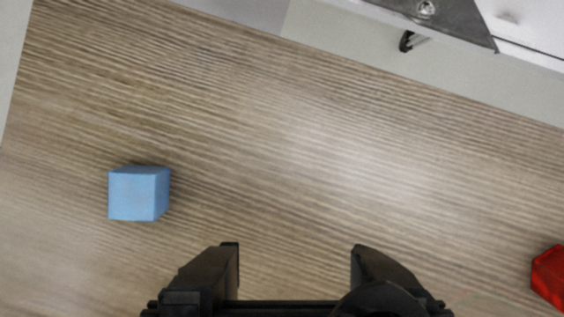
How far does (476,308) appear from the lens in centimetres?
27.6

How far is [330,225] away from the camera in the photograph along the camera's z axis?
270mm

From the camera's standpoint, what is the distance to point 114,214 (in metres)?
0.24

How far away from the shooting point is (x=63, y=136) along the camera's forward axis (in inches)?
10.45

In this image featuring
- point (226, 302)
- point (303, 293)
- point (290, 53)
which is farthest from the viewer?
point (303, 293)

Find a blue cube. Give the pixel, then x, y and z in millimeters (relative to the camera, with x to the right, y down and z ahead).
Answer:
(141, 199), at (-86, 25, 240)

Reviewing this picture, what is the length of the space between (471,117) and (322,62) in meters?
0.10

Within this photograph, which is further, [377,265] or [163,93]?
[163,93]

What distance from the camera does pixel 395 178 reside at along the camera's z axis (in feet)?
0.87

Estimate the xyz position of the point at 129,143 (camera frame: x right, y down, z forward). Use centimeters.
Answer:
(-10.2, -1.0, 26.5)

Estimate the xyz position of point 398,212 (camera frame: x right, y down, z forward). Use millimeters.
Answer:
(79, 37, 268)

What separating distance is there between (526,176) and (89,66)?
0.980 feet

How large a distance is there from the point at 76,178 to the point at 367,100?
0.20 m

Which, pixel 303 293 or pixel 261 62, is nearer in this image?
pixel 261 62

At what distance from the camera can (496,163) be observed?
26.2 centimetres

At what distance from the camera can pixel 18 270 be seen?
278 mm

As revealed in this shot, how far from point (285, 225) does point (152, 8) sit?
16.8 cm

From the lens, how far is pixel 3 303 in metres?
0.28
